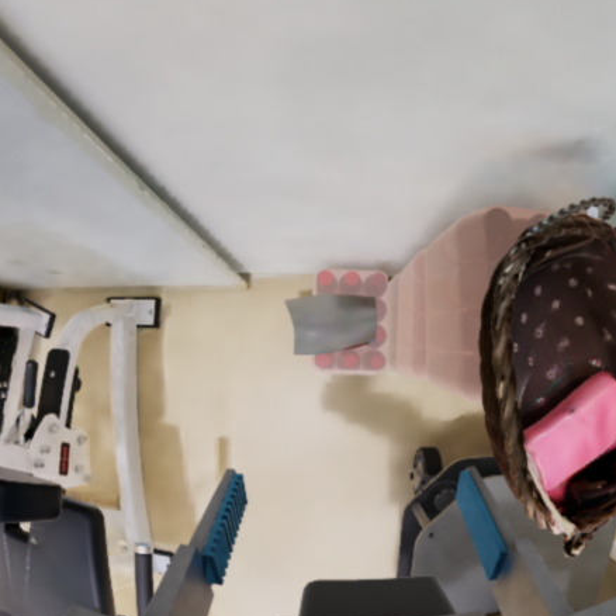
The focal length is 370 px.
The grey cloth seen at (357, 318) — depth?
approx. 80.7 centimetres
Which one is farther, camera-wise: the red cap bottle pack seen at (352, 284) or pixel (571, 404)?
the red cap bottle pack seen at (352, 284)
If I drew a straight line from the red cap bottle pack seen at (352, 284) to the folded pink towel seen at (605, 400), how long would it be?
approx. 59.5 centimetres
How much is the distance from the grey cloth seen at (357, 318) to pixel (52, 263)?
approx. 77.5 centimetres
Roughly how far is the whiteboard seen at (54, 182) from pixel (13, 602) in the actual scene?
approx. 80.2 centimetres
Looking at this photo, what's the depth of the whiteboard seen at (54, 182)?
approx. 38.0 centimetres
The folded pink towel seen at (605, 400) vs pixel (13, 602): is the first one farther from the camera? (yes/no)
no
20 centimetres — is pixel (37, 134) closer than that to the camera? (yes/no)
no
